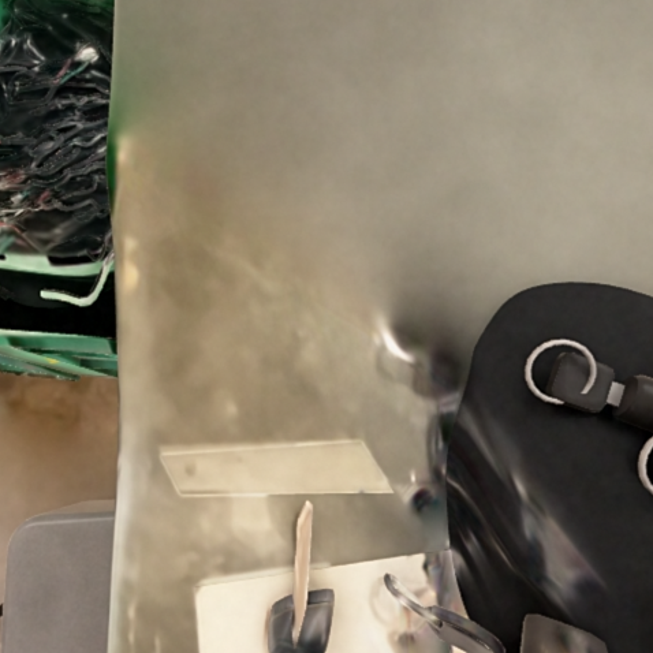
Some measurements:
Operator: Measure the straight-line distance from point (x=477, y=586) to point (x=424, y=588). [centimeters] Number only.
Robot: 2.0
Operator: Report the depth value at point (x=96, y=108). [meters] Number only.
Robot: 0.623
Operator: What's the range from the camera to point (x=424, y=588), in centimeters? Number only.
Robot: 16.2
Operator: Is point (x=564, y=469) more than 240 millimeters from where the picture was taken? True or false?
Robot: false
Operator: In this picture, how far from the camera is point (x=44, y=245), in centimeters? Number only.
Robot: 51.1
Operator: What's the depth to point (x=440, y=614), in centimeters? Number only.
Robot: 13.6
